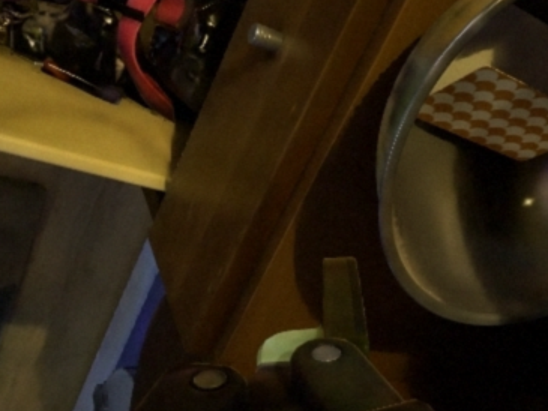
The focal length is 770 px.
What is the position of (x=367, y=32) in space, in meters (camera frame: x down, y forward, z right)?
(-0.083, 0.372, 0.045)

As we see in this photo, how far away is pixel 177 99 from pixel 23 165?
3.227 ft

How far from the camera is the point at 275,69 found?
422mm

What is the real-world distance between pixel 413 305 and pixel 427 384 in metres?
0.081

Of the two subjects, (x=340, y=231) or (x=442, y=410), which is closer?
(x=340, y=231)

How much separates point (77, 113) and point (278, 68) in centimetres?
21.8

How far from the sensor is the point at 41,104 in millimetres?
567

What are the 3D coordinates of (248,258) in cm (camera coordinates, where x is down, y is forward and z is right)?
(3.0, 42.4, -1.4)

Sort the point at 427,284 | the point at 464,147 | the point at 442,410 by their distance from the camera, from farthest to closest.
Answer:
the point at 442,410
the point at 464,147
the point at 427,284

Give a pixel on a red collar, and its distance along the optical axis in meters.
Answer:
(158,98), 0.612 meters

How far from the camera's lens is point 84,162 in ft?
1.730

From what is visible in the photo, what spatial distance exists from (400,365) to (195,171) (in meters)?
0.183

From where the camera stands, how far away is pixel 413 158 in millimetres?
395

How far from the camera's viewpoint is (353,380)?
11.1cm

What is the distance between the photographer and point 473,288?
1.290 ft

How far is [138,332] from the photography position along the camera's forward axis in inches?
67.28

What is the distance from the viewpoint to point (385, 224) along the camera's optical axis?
1.056 feet
